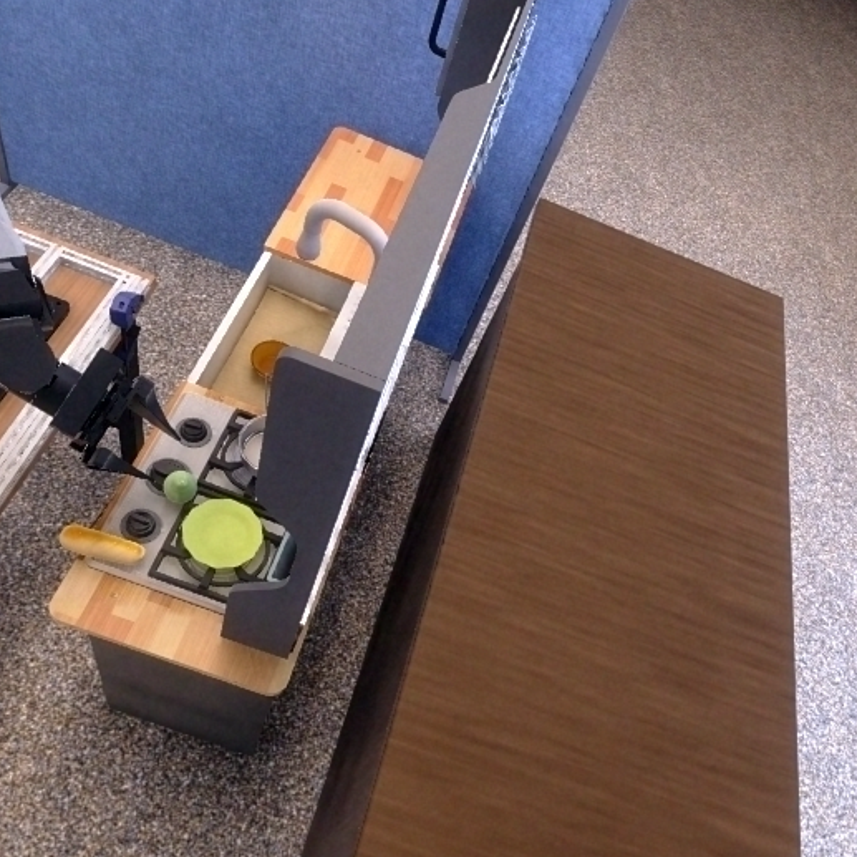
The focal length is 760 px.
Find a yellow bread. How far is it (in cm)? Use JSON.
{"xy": [105, 547], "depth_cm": 89.5}
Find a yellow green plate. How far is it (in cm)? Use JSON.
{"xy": [222, 537], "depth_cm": 94.0}
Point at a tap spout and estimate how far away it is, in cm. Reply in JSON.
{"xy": [324, 206], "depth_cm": 99.6}
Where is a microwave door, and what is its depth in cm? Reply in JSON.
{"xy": [440, 9], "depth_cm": 95.1}
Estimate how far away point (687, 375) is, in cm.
115.0
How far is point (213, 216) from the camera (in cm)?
178.4
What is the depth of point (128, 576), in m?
0.911
